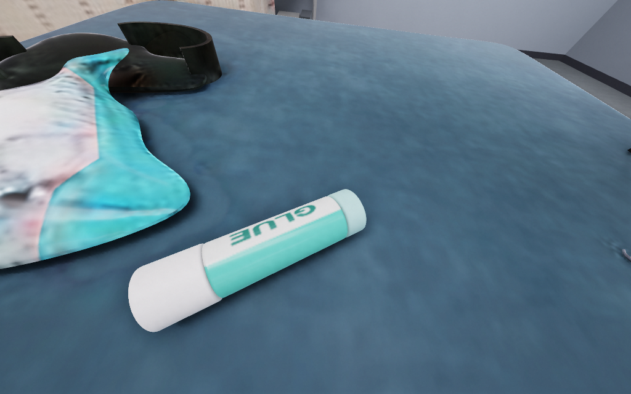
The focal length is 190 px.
Which is closer to the camera if you compare the point at (x=187, y=196) and the glue stick seen at (x=234, y=266)?
=> That would be the glue stick seen at (x=234, y=266).
Which is closer to the camera if you compare the point at (x=386, y=128) and the point at (x=229, y=232)?
=> That would be the point at (x=229, y=232).
Which is closer to the camera if you compare the point at (x=252, y=141) and the point at (x=299, y=111)?
=> That would be the point at (x=252, y=141).
